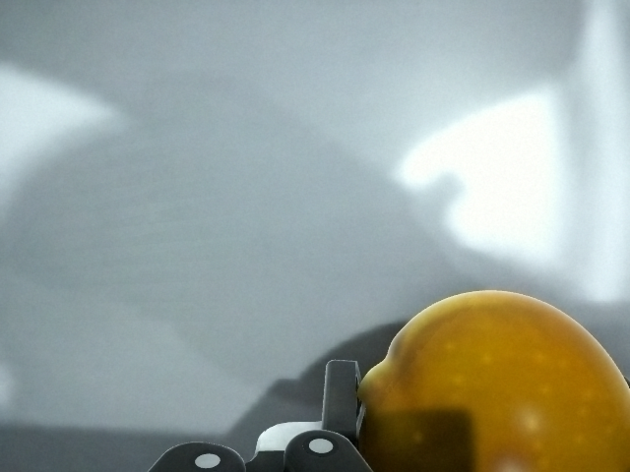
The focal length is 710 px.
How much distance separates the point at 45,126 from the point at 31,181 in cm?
1.5

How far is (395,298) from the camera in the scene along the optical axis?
0.185 m

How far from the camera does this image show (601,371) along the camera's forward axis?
134 millimetres

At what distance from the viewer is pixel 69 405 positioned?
7.69 inches

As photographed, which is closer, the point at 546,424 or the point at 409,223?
the point at 546,424

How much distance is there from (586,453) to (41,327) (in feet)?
0.456

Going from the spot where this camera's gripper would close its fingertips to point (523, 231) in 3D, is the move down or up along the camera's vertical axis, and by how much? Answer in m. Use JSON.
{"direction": "up", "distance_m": 0.039}

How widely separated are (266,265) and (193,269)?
0.063 feet

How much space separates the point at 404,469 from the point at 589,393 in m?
0.037

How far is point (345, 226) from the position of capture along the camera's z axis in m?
0.181

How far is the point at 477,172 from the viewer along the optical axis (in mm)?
177

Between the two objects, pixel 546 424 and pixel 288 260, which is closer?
pixel 546 424

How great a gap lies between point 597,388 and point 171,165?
11.1 cm

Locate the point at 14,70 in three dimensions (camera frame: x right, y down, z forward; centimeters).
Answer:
(-7.5, -4.1, 17.5)

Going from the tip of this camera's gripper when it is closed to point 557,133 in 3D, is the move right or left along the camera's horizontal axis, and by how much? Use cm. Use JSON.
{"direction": "right", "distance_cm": 2.4}

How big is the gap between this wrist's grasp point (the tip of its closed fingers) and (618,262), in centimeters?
5.4

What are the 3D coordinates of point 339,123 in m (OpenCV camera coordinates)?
(0.006, -0.028, 0.176)

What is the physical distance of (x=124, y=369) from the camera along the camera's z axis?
192mm

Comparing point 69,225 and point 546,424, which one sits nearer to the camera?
point 546,424

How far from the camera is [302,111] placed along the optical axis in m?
0.175

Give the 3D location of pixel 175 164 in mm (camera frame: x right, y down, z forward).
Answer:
(-35, -18, 179)

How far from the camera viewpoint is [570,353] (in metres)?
0.132

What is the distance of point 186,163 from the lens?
179 millimetres

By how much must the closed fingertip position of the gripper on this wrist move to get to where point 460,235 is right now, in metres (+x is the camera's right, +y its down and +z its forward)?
(0.001, -0.038, 0.013)
